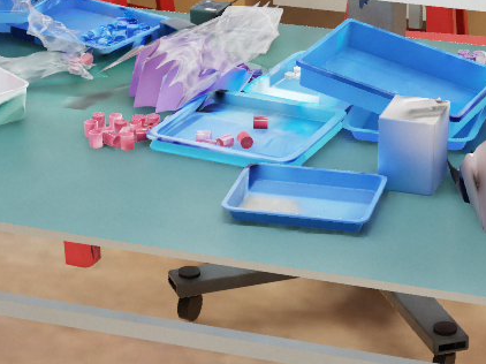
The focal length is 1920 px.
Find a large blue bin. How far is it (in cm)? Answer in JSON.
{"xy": [371, 73], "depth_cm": 409.8}
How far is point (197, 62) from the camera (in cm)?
409.9
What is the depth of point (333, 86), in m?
3.977
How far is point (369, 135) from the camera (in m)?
3.942
